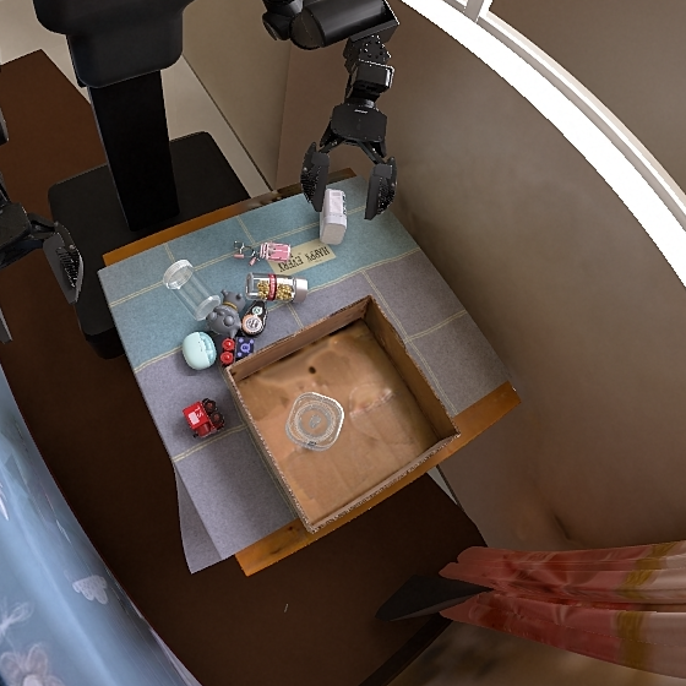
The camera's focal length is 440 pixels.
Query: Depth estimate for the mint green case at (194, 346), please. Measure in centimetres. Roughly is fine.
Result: 62
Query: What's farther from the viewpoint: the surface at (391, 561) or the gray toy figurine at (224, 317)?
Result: surface at (391, 561)
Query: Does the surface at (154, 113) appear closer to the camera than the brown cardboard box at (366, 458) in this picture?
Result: No
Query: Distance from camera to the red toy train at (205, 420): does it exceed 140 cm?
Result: No
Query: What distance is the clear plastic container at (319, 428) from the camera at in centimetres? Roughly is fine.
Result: 58
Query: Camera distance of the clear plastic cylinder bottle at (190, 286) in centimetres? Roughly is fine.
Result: 63
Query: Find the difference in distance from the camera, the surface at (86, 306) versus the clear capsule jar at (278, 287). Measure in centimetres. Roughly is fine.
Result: 27
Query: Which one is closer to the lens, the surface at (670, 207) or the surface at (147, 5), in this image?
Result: surface at (147, 5)
